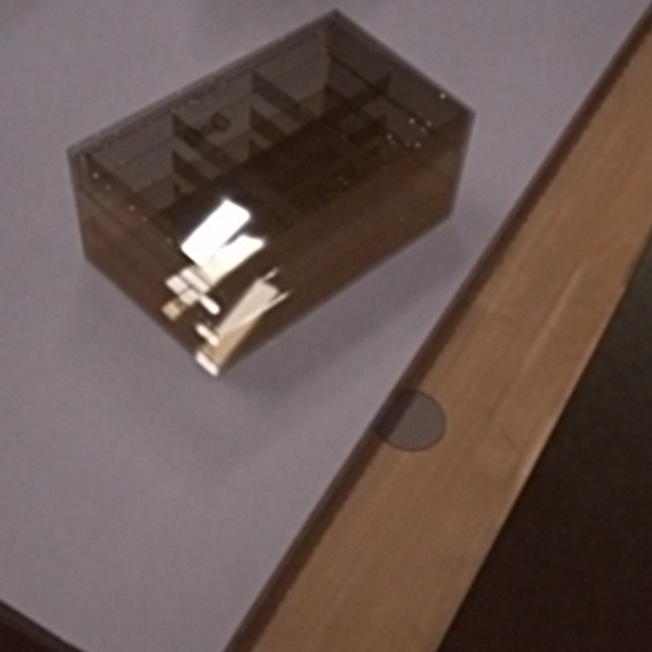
What would you say the width of the smoky clear storage box is?
Around 6.7 inches.

I'd like the real length of the smoky clear storage box, please.
Around 10.1 inches.

What depth does the camera see the smoky clear storage box at?
Around 29.5 inches.

